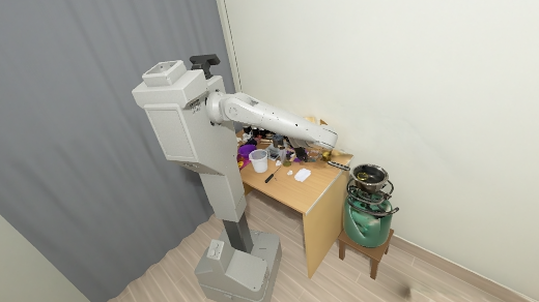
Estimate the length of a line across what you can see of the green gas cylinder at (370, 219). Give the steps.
Actual size ≈ 38.4 cm
Edge pixels: (368, 248), (372, 192)
Size in pixels = √((372 - 368)² + (248 - 192)²) = 56 px
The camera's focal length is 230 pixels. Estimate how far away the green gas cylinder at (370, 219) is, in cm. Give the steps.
Distance from the camera = focal length · actual size / size in pixels = 230 · 38.4 / 56 = 157.7 cm
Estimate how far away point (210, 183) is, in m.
1.318
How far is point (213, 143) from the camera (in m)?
1.105
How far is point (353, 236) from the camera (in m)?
1.553
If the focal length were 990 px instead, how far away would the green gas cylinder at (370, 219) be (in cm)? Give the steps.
Distance from the camera = focal length · actual size / size in pixels = 990 · 38.4 / 56 = 678.9 cm
